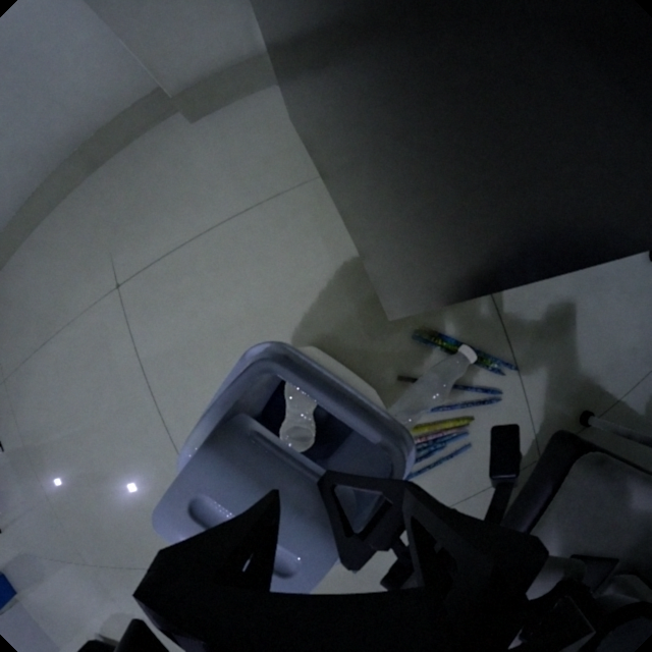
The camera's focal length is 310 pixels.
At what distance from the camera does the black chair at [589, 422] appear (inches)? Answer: Approximately 15.5 in
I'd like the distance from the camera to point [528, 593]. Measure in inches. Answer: Approximately 4.4 in
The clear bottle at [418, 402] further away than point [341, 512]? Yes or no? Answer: Yes
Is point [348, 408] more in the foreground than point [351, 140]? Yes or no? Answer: No
